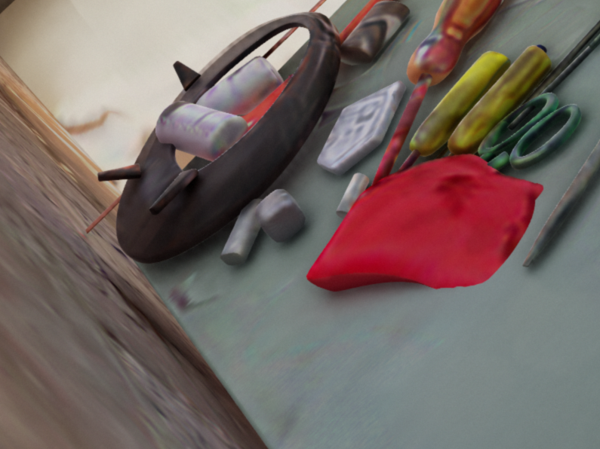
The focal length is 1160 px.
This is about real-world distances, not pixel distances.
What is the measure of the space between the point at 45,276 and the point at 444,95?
11.26 inches

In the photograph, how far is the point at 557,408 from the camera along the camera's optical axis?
508 mm

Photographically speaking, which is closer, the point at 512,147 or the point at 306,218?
the point at 512,147

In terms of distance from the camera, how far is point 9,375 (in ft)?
1.15

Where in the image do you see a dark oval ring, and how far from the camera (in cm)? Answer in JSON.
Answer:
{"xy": [187, 217], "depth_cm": 79.2}

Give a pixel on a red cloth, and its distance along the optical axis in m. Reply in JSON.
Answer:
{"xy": [428, 218], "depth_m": 0.632}

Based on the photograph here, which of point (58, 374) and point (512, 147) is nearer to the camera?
point (58, 374)

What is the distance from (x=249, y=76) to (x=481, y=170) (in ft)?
0.90

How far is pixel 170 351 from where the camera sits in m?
0.76

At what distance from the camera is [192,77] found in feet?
2.99

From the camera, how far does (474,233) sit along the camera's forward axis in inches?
24.19

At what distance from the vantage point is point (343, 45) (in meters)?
0.82

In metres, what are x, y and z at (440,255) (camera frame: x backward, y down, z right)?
(-0.619, 0.017, 0.075)

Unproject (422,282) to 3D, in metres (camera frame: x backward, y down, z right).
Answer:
(-0.620, 0.031, 0.065)

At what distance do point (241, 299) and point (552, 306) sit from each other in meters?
0.23

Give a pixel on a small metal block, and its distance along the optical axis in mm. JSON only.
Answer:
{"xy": [272, 211], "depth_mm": 722}

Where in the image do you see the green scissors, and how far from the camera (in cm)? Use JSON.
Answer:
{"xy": [494, 155], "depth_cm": 64.9}

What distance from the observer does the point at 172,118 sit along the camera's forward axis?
2.810 ft

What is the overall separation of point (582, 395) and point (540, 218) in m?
0.12

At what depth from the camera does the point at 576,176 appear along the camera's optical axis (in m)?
0.58

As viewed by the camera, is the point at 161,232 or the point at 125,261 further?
the point at 125,261
